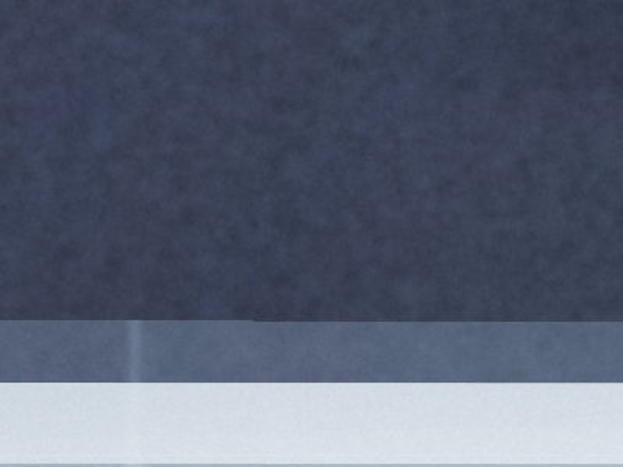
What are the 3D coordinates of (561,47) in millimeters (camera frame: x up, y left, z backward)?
(15, -21, -144)

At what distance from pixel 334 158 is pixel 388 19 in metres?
0.01

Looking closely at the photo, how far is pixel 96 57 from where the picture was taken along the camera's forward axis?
0.14 m

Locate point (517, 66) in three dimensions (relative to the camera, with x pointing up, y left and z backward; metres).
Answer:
(0.014, -0.017, -0.144)

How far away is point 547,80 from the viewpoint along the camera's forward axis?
144 millimetres

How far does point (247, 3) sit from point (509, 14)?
0.02 metres

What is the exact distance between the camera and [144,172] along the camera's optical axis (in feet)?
0.47

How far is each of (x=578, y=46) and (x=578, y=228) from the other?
1.5 centimetres

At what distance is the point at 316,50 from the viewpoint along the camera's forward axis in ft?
0.47

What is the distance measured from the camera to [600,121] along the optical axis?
14.3cm

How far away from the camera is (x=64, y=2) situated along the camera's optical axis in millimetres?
144

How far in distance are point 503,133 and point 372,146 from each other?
0.01 m

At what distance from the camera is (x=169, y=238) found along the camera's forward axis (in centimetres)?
14.1

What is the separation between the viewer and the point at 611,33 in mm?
145

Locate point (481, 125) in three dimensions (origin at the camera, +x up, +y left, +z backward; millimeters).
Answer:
(9, -14, -143)

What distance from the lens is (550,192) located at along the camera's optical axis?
0.14 metres
